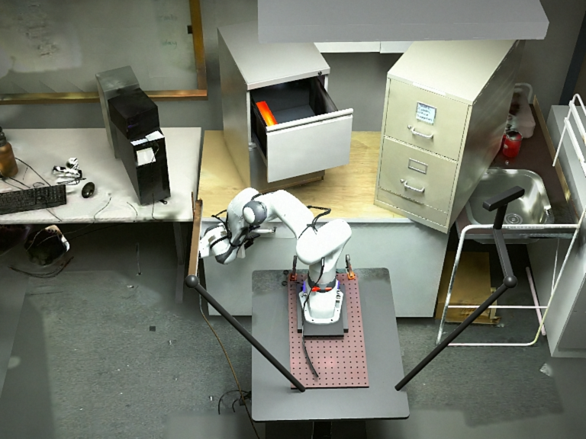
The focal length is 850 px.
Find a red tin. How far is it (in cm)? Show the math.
Pixel: (513, 152)
Opposite edges: (510, 156), (515, 130)
Size in the image = sqrt((515 - 510)**2 + (156 - 130)**2) = 26 px
Physical size ~ 13.7 cm
Depth = focal length * physical size / size in the image = 850 * 13.7 / 26 = 447.9 cm
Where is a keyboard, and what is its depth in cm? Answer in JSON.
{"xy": [24, 203], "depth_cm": 431.1}
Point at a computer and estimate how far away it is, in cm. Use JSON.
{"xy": [148, 165], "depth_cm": 414.2}
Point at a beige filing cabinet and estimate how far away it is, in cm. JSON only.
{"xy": [478, 87], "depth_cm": 346.1}
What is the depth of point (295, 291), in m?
3.66
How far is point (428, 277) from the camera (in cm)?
435.2
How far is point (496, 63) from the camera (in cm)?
357.9
